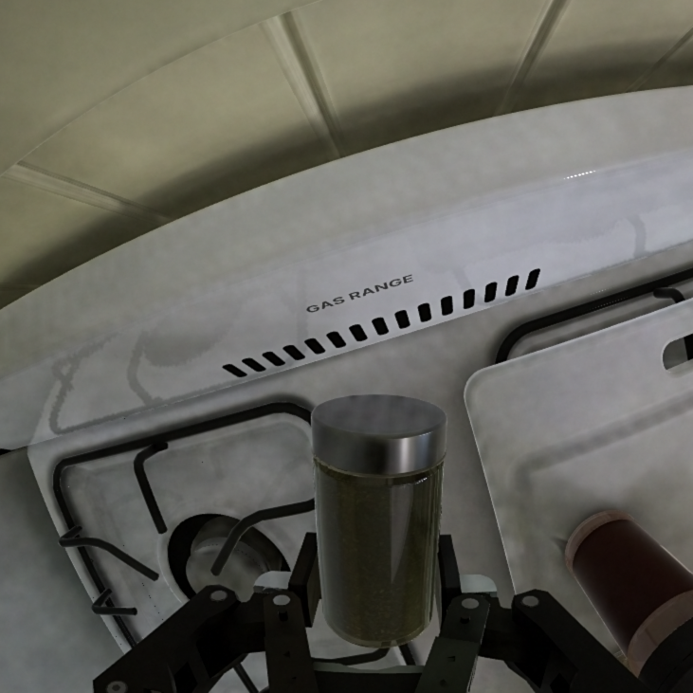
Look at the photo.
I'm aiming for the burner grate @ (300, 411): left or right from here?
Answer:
From what I can see, left.
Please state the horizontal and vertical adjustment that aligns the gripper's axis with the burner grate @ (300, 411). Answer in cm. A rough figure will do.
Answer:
It's 5 centimeters left and 3 centimeters up.
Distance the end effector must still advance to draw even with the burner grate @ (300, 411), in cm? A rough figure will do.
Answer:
9 centimeters.
